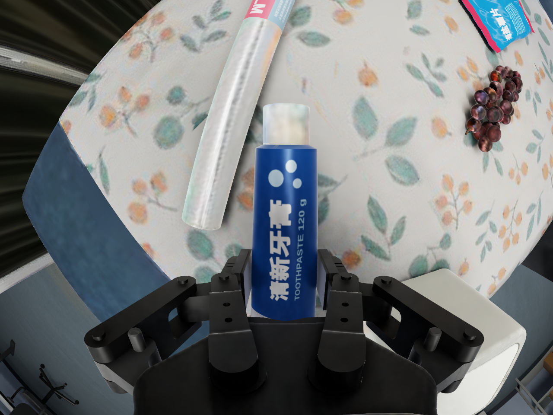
Of the spot at [236, 25] and the spot at [335, 279], the camera is closer to the spot at [335, 279].
In this photo, of the spot at [92, 305] and the spot at [185, 49], the more distant one is the spot at [92, 305].
From the lens, the spot at [262, 122] is about 22.6 cm away.
